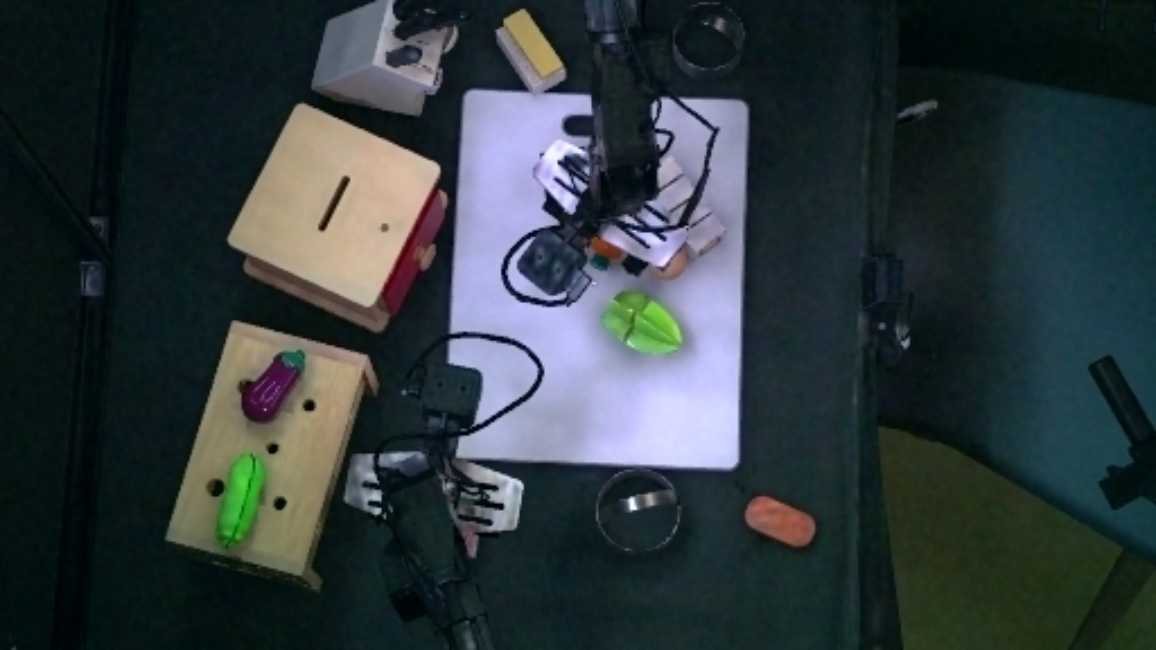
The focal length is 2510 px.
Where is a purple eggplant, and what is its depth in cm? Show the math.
Position in the image: (276, 391)
Opposite edges: (250, 419), (297, 350)
Apparent span = sqrt((297 - 250)^2 + (419 - 350)^2) = 83 px
True span: about 7.5 cm
Depth = focal length * true span / apparent span = 2510 * 7.5 / 83 = 226.8 cm
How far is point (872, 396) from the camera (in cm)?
236.2
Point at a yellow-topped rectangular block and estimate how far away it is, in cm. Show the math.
Position in the image: (527, 44)
Opposite edges: (512, 14), (553, 74)
Apparent span = sqrt((553 - 512)^2 + (74 - 14)^2) = 73 px
True span: about 7.4 cm
Depth = focal length * true span / apparent span = 2510 * 7.4 / 73 = 254.4 cm
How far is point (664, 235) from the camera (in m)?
2.250
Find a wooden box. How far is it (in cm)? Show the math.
Position in the image: (335, 251)
Opposite edges: (257, 180), (431, 259)
Apparent span = sqrt((431 - 257)^2 + (259 - 180)^2) = 191 px
True span: about 17.5 cm
Depth = focal length * true span / apparent span = 2510 * 17.5 / 191 = 230.0 cm
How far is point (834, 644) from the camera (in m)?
2.306
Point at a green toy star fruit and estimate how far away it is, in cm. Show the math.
Position in the image: (610, 319)
Opposite edges: (610, 333), (634, 291)
Apparent span = sqrt((634 - 610)^2 + (333 - 291)^2) = 48 px
True span: about 4.7 cm
Depth = focal length * true span / apparent span = 2510 * 4.7 / 48 = 245.8 cm
